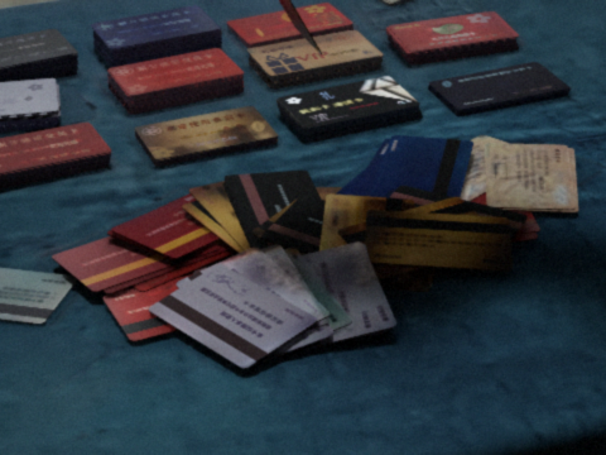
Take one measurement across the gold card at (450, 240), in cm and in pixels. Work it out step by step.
Real span ≈ 8.6 cm
Edges: (365, 236), (511, 244)
Span in the image = sqrt((511 - 365)^2 + (244 - 236)^2) = 146 px
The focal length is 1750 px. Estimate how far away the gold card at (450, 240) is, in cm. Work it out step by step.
Depth = focal length * real span / span in the image = 1750 * 8.6 / 146 = 103.1 cm
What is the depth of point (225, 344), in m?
0.94
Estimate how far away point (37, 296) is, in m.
1.00
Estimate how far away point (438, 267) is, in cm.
100.6
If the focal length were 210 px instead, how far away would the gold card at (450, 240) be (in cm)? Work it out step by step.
Depth = focal length * real span / span in the image = 210 * 8.6 / 146 = 12.4 cm
